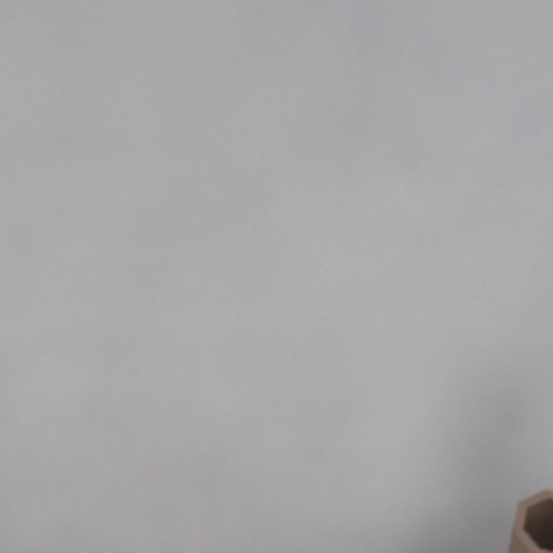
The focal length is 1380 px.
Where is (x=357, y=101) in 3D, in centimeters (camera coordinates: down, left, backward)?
(-2.4, -1.1, -18.5)

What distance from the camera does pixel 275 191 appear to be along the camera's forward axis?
0.196 metres

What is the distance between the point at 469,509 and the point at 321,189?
0.079 metres

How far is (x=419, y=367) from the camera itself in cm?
22.2

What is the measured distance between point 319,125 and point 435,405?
0.061m

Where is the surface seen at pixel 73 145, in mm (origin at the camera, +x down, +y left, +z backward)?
(-18, 28, -191)

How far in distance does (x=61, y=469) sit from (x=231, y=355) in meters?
0.042

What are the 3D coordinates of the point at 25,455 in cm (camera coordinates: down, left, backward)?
(3.0, 4.3, -23.8)

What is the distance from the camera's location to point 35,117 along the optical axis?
0.187m

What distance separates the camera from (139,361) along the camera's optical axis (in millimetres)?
221

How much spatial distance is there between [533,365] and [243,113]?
0.068 m

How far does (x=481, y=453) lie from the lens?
0.775ft

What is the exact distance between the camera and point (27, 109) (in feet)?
0.611

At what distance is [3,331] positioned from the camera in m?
0.216

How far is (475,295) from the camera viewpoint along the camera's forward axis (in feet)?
0.690

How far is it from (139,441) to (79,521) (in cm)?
2.5

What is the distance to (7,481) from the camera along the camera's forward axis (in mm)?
242
